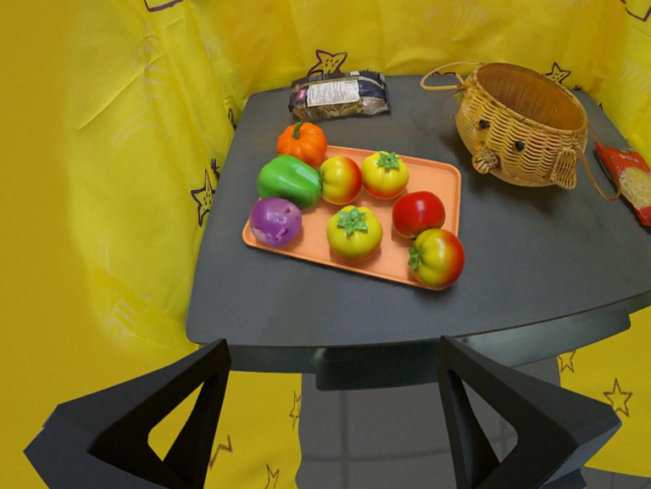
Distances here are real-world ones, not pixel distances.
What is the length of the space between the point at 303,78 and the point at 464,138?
1.217 feet

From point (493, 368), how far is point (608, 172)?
63.2 centimetres

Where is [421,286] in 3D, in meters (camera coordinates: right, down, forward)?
(0.120, 0.052, 0.339)

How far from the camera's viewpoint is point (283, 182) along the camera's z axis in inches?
15.35

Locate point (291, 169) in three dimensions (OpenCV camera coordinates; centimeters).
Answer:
(-4.8, -10.5, 38.9)

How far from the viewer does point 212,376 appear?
0.099m

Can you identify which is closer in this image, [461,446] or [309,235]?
[461,446]

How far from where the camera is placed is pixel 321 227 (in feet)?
1.365

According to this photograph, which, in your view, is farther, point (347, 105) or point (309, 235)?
point (347, 105)

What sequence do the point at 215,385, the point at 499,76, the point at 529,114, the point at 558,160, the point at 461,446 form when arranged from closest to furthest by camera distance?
the point at 461,446
the point at 215,385
the point at 558,160
the point at 499,76
the point at 529,114

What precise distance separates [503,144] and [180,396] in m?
0.428

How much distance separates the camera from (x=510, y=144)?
31.7 centimetres

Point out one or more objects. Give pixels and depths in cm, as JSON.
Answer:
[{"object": "purple onion", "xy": [279, 229], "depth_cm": 36.8}, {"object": "red yellow tomato", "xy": [434, 250], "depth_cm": 29.7}, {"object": "dark food bag", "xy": [353, 94], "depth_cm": 50.2}, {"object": "wicker basket", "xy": [521, 128], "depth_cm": 29.4}]

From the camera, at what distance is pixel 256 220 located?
1.224 feet

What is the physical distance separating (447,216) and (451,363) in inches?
13.28

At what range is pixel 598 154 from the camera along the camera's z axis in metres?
0.383

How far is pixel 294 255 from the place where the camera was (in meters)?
0.389

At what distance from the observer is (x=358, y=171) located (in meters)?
0.385
